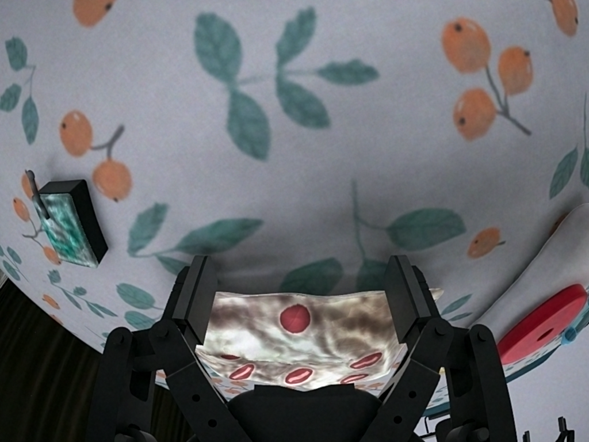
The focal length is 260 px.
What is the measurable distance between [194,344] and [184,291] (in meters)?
0.023

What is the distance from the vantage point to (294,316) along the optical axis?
12.1cm

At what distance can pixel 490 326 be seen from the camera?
0.487 feet

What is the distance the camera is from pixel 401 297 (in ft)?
0.332

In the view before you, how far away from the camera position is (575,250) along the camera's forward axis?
92 mm

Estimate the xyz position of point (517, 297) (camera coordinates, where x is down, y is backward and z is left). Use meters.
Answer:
(0.055, -0.131, -0.160)

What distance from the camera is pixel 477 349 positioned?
0.229 ft

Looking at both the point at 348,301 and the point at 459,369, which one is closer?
the point at 459,369

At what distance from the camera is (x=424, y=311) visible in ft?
0.286

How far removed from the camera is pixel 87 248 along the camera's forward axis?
0.102 m

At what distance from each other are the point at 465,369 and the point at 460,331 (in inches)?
0.80

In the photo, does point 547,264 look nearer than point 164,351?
No

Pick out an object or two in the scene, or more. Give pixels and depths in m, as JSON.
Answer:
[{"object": "red round disc", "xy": [530, 328], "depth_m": 0.111}, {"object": "small green box", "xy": [67, 205], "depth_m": 0.086}]

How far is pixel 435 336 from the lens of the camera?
7.7 cm

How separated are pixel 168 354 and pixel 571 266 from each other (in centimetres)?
22.3

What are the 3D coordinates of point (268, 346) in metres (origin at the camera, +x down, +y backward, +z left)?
(0.066, -0.125, 0.013)

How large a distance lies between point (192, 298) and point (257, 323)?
0.139 feet

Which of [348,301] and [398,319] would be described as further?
[348,301]
